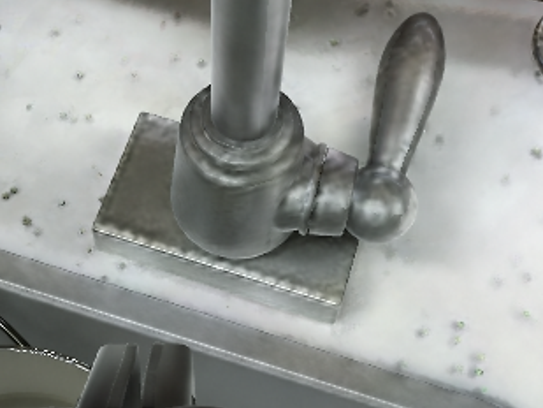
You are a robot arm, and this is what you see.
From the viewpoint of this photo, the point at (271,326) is 31.8 centimetres away.
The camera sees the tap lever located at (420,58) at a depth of 29.6 centimetres.
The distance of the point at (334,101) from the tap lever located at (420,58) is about 6.7 centimetres.
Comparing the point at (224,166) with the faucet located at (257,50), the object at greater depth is the point at (224,166).
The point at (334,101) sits 35.9 centimetres from the camera.
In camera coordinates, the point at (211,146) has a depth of 26.4 centimetres.
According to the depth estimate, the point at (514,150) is 35.4 centimetres from the camera.
